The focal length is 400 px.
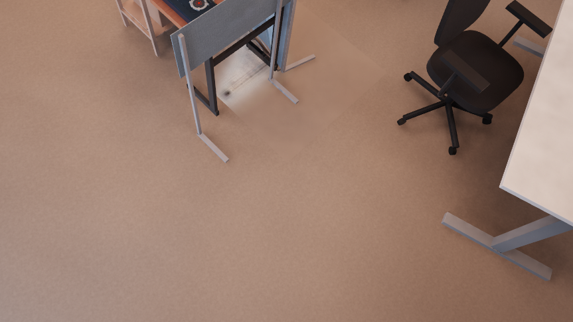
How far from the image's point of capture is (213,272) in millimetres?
2158

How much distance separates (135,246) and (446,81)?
1.869 metres

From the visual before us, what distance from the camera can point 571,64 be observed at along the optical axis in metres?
2.034

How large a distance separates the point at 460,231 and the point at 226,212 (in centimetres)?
135.7

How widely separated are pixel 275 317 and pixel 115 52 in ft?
6.368

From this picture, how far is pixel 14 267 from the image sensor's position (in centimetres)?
206.5

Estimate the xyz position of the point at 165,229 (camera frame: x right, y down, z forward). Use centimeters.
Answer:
(-66.5, 37.6, 222.2)

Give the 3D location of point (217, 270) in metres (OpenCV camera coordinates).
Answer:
(-0.369, 0.584, 2.165)

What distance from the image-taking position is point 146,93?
8.361 feet

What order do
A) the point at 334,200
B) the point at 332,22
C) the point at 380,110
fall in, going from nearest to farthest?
the point at 334,200 < the point at 380,110 < the point at 332,22

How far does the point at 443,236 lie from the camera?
237.6 centimetres

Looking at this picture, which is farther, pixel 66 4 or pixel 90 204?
pixel 66 4

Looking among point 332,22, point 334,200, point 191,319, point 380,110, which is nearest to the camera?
point 191,319

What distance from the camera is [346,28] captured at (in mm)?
2933

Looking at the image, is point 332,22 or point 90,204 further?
point 332,22

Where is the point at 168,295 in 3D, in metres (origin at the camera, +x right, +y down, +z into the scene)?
(-0.609, 0.694, 2.089)

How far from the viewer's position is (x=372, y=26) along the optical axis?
9.738 feet

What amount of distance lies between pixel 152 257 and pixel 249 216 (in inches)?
22.02

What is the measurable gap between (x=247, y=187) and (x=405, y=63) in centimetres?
144.9

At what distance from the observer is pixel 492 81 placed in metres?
2.261

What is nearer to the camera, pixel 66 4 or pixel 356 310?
pixel 356 310

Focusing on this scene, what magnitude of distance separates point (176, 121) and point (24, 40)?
3.877 feet

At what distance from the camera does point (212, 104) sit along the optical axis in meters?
2.433
